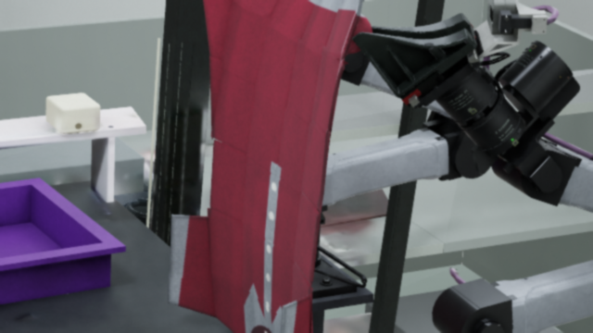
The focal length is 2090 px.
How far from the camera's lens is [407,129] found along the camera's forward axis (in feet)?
10.962

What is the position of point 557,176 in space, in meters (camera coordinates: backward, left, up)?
(-2.269, -0.283, -0.011)

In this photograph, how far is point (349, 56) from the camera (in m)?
2.649

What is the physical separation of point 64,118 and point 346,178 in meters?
0.456

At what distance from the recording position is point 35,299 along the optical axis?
8.756 feet

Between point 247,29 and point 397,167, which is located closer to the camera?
point 247,29

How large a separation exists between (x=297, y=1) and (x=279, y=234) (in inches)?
10.68

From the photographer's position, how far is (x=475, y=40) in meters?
2.220

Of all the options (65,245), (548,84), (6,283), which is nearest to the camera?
(548,84)

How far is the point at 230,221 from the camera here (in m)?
2.529

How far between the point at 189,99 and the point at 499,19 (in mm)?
1025

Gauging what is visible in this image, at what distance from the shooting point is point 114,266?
2785 millimetres

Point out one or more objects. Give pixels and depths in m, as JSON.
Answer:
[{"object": "small cream box", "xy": [82, 117], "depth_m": 2.958}, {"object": "red garment", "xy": [270, 280], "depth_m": 2.464}]

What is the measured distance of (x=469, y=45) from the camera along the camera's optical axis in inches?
86.04

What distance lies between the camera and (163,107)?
315.6 centimetres

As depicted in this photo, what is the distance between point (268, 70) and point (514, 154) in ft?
1.101

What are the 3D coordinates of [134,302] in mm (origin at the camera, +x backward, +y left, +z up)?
(-2676, 207, -174)

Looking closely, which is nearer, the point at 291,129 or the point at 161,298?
the point at 291,129
